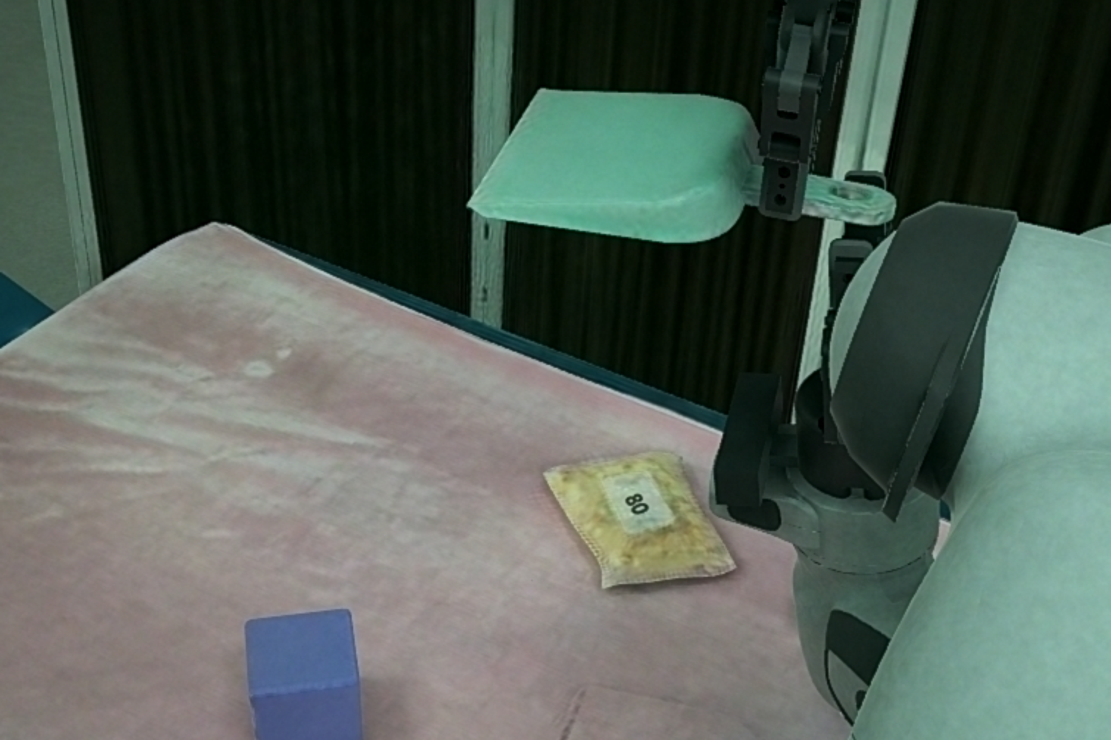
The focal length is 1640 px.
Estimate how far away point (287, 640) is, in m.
1.095
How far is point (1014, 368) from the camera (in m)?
0.524
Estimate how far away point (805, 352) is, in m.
1.942
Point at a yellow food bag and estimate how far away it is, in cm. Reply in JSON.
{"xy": [629, 517], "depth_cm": 130.1}
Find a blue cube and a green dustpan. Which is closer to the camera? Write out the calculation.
Blue cube: at (322, 681), depth ~ 107.0 cm
Green dustpan: at (645, 155), depth ~ 83.5 cm
Compare the depths: 83.5 < 107.0
Answer: green dustpan
